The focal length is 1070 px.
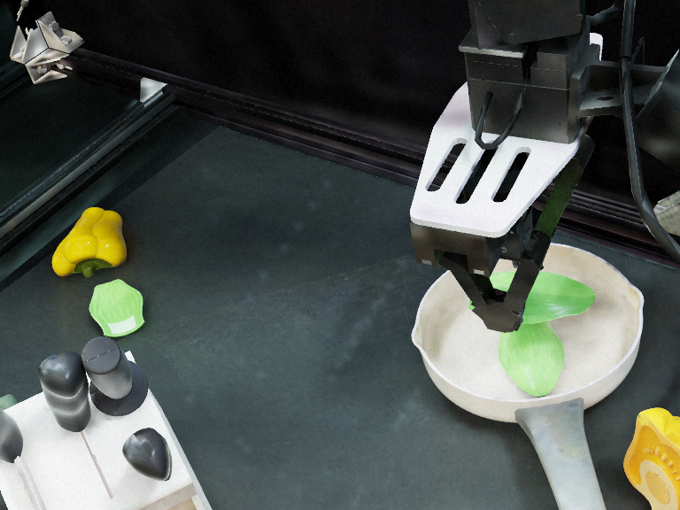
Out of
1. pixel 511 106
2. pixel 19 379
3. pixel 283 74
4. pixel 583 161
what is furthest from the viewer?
pixel 283 74

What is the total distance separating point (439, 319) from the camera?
604 mm

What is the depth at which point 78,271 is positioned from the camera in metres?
0.717

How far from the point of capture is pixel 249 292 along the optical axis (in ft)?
2.201

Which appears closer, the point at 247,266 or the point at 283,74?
the point at 247,266

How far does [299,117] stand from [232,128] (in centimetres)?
6.6

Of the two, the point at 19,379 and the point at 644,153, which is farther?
the point at 19,379

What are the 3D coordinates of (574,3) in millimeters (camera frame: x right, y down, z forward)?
(91, -98, 417)

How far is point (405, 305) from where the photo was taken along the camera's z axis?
0.636m

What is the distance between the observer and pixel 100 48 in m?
0.912

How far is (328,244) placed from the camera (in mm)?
691

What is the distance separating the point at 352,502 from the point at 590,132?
0.254m

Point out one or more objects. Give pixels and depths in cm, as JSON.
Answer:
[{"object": "black utensil handle", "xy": [113, 380], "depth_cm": 40.5}, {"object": "toy paring knife", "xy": [143, 451], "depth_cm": 38.6}, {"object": "toy kitchen knife", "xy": [61, 392], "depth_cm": 39.5}]

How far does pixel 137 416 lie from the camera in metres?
0.445

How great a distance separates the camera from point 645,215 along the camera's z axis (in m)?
0.415

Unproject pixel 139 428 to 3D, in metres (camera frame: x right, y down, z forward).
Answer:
(-0.083, 0.072, 0.444)

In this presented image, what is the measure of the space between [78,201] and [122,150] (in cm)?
5.5

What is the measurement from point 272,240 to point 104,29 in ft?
0.947
